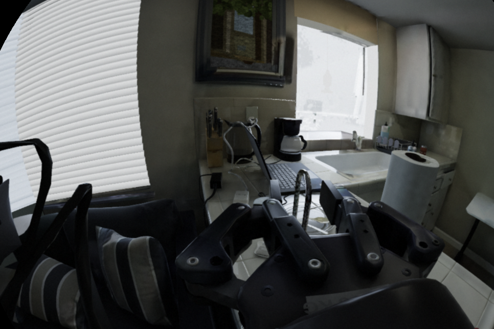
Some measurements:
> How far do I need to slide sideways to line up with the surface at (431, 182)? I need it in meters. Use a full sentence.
The left/right gap between the gripper fingers and the surface at (431, 182) measures 0.209 meters right.
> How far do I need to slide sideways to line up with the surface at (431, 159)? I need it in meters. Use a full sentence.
The left/right gap between the gripper fingers and the surface at (431, 159) measures 0.235 meters right.
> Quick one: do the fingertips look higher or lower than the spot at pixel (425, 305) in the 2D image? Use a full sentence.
The fingertips are higher in the 2D image.
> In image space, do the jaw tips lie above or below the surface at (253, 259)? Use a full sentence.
The jaw tips appear above the surface at (253, 259) in the photo.
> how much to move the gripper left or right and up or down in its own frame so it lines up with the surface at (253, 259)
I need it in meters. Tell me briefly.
The gripper should go 0.051 meters left and 0.268 meters down.
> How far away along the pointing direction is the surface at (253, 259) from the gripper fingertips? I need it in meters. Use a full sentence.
The approach-axis offset between the TCP and the surface at (253, 259) is 0.187 meters.
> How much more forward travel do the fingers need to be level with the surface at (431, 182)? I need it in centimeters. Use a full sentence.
Along the gripper's pointing direction, the surface at (431, 182) lies ahead of the fingertips by 4.3 centimeters.
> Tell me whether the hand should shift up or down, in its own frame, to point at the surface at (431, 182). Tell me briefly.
Move the gripper down.
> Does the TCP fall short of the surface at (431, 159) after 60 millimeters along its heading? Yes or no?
Yes.
